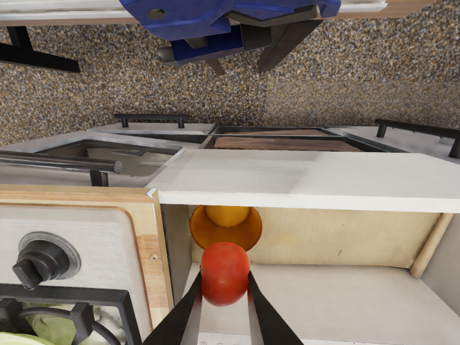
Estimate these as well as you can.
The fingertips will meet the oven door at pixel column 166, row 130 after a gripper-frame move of 15.6 cm left, 16.6 cm up and 33.7 cm forward.
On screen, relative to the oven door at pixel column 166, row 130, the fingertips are lower.
